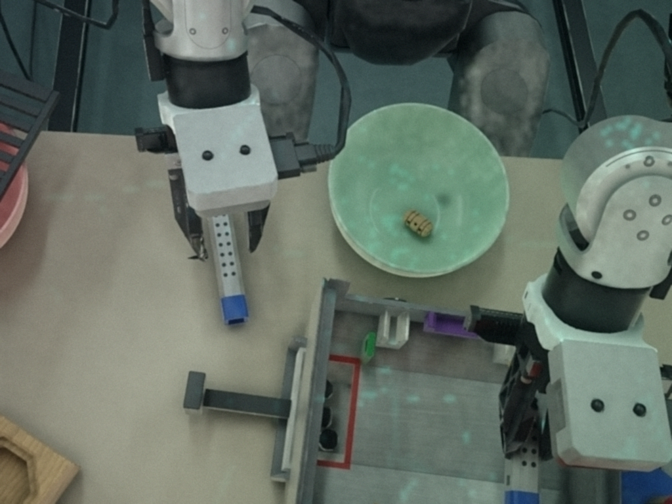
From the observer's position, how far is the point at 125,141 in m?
0.60

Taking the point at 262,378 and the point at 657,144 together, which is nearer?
the point at 657,144

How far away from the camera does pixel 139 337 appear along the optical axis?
21.86 inches

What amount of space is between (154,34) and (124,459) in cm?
27.5

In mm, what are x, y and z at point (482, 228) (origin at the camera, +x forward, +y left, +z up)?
(585, -107, 18)

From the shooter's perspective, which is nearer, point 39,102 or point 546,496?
point 546,496

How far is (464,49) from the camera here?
80.6 centimetres

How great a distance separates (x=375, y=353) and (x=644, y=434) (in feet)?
0.69

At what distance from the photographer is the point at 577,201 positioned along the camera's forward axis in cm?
36.1

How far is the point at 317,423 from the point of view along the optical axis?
0.46 metres

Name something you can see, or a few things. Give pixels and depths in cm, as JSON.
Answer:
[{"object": "green bowl", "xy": [466, 217], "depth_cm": 60.1}, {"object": "small brown cylinder", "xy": [419, 224], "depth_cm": 59.1}, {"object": "perforated grey tube", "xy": [225, 272], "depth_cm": 55.7}, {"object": "grate", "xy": [46, 98], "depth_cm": 53.8}]

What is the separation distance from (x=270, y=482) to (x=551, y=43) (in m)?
1.33

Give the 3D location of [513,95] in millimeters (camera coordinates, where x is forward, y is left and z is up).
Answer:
(802, -178, 157)

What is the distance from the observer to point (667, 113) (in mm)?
1608

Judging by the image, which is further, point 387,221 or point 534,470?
point 387,221

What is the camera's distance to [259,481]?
0.54m

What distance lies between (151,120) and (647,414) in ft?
4.07

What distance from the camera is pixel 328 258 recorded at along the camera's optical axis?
592mm
